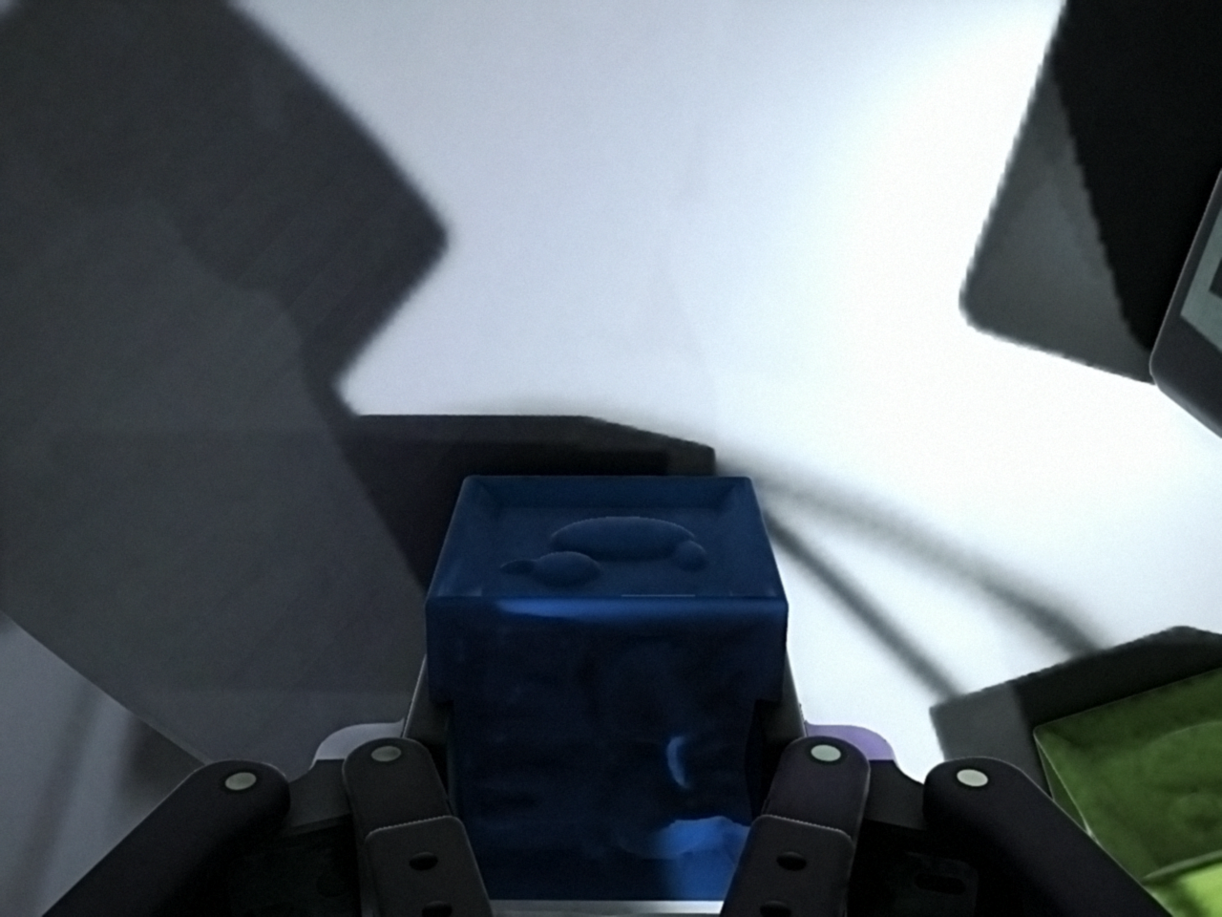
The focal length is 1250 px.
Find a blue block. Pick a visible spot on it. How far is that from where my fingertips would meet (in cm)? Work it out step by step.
Where the fingertips would meet: at (607, 671), depth ~ 21.9 cm
Blue block: at (573, 786), depth ~ 19.6 cm
Forward = object depth - fingertip depth = 19.6 - 21.9 = -2.3 cm
Right of the fingertips ~ -0.5 cm
Down from the fingertips ~ 1.4 cm
Total distance = sqrt(forward**2 + right**2 + down**2) = sqrt((-2.3)**2 + (-0.5)**2 + 1.4**2) = 2.7 cm
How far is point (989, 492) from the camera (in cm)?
24.7
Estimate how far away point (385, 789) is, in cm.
16.3
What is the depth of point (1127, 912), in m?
0.140
